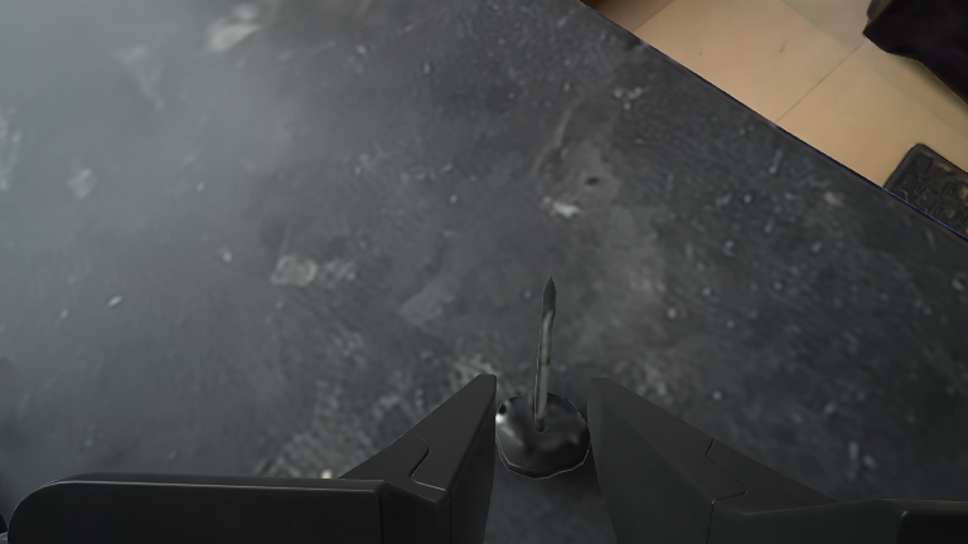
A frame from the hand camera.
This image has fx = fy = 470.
the surface at x=387, y=105 offset above or below gripper aim (wrist camera) (centimetres): up by 7
lateral correction for the surface at x=100, y=137 (centimetres): left by 16
gripper-frame up/down to the surface at x=100, y=137 (centimetres): up by 6
Aim at the nail @ x=535, y=447 image vertical direction: down
distance from fingertips to the surface at x=967, y=335 (centimetres): 16
